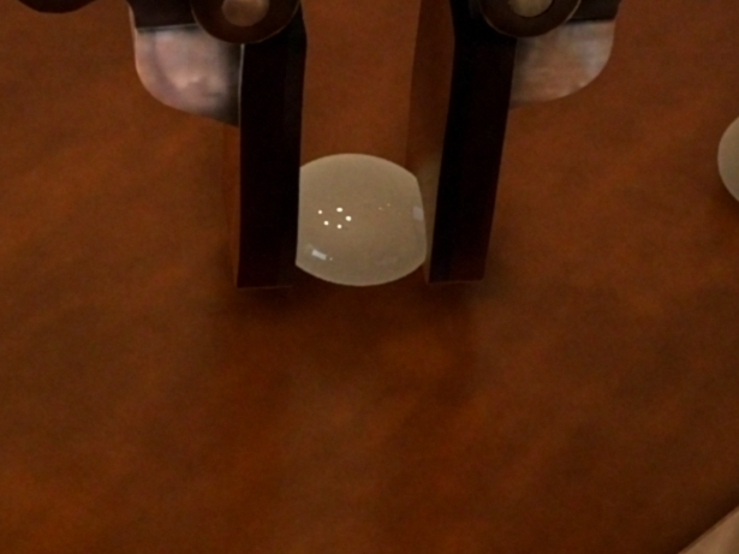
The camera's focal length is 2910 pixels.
Estimate the camera's range to the glass pebble at pixel (383, 222). Answer: About 344 millimeters.
What's the spatial distance between the spot at pixel (577, 464) and the glass pebble at pixel (383, 222)? Answer: About 37 millimeters.
distance camera the spot at pixel (470, 407) Answer: About 339 millimeters.
How far back from the lens is the spot at pixel (13, 258)? Answer: About 354 millimeters.
What's the distance from my viewpoint to the spot at pixel (577, 464)? Answer: About 333 millimeters.
what is distance of the spot at pixel (184, 3) to the camera Answer: About 319 millimeters.
The spot at pixel (153, 237): less than 800 millimeters from camera? (Y/N) Answer: Y.
